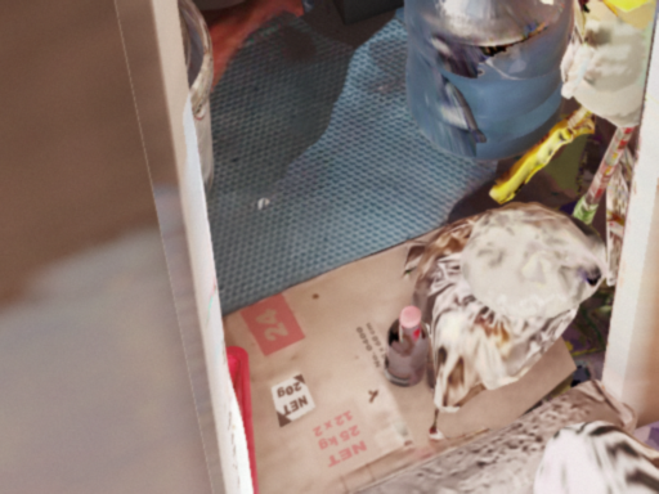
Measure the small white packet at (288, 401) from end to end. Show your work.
Actual size ≈ 5.9 cm
Opposite edges: (275, 407), (310, 392)
Apparent size = √((310 − 275)² + (407 − 392)²) = 38 px
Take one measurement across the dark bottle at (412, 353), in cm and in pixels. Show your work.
Actual size ≈ 6.3 cm
Opposite edges: (386, 351), (427, 355)
Apparent size = √((427 − 386)² + (355 − 351)²) = 41 px
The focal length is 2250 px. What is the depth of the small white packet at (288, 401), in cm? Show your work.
Depth = focal length × actual size ÷ apparent size = 2250 × 5.9 ÷ 38 = 349.3 cm
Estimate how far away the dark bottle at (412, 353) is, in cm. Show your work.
Depth = focal length × actual size ÷ apparent size = 2250 × 6.3 ÷ 41 = 345.7 cm
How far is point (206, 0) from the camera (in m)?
3.858
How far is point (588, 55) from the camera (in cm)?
280.7
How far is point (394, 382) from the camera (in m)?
3.491
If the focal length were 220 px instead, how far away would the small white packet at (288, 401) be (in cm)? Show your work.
Depth = focal length × actual size ÷ apparent size = 220 × 5.9 ÷ 38 = 34.2 cm
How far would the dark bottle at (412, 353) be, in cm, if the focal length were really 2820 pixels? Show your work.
Depth = focal length × actual size ÷ apparent size = 2820 × 6.3 ÷ 41 = 433.3 cm
